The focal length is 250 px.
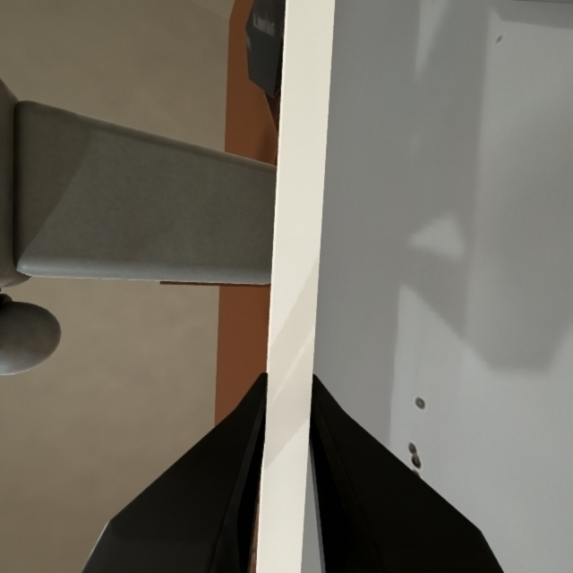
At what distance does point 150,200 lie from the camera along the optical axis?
28.0 cm

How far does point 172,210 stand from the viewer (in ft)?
0.953

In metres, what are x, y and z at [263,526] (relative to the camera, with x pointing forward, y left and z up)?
(0.098, 0.009, -0.092)

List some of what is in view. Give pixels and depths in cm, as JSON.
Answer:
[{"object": "long white strip", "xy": [295, 285], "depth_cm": 9.4}]

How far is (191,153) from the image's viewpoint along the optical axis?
0.296 metres

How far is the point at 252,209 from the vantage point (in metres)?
0.332

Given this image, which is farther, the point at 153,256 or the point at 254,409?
the point at 153,256

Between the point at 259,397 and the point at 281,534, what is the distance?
0.059 meters

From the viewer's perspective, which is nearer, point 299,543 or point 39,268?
point 299,543

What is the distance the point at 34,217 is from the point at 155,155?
12.8cm

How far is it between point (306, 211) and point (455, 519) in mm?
87

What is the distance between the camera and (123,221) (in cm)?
27.0

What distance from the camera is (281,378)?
0.314 ft

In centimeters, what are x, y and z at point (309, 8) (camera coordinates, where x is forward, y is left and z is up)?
(9.0, -0.8, 9.8)

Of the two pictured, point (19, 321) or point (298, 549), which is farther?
point (19, 321)

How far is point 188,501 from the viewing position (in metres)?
0.046

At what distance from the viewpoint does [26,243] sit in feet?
0.779

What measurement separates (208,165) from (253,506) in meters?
0.321
